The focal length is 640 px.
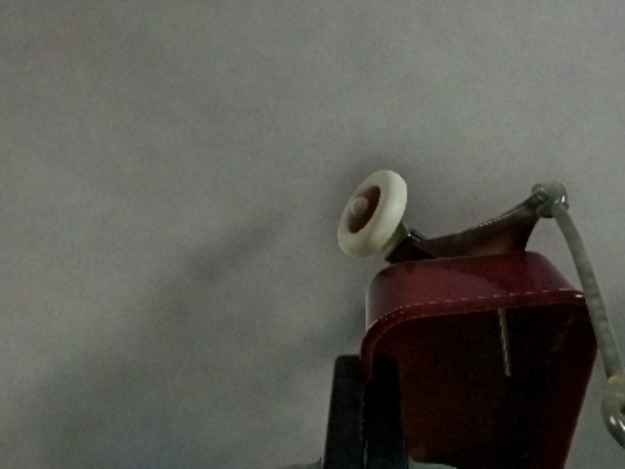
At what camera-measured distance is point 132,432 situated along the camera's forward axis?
0.691ft

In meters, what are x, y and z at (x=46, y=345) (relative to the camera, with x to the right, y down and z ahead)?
(-0.074, 0.032, 0.189)

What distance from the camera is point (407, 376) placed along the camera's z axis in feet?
0.499

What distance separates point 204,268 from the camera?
0.176 meters

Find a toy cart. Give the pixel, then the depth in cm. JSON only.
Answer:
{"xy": [450, 284], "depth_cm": 12.3}

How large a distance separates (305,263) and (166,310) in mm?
42

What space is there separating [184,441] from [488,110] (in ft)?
0.468

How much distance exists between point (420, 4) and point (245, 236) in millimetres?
72

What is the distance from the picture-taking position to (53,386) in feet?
0.651

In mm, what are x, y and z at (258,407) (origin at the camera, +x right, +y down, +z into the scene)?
(-16, 55, 207)

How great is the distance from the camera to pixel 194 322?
186mm

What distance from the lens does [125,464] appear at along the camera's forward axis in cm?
21.9

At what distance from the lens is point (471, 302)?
4.52 inches

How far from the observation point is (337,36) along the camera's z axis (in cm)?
14.3

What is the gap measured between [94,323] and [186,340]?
0.025m
